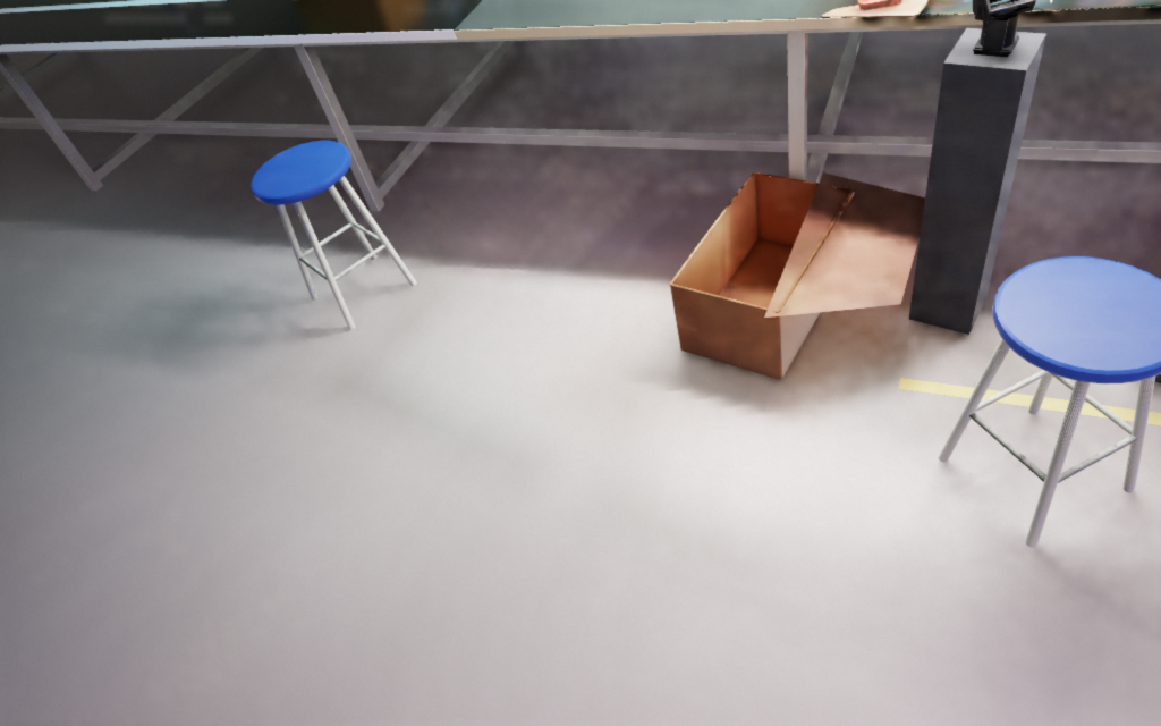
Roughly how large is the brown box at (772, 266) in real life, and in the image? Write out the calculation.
Physical span ~ 49.4 cm
Edges: (696, 246), (901, 302)
Span in pixels = sqrt((901 - 696)**2 + (302 - 246)**2) = 213 px
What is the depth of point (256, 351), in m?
2.355
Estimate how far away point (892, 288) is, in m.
1.767
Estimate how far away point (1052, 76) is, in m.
2.516
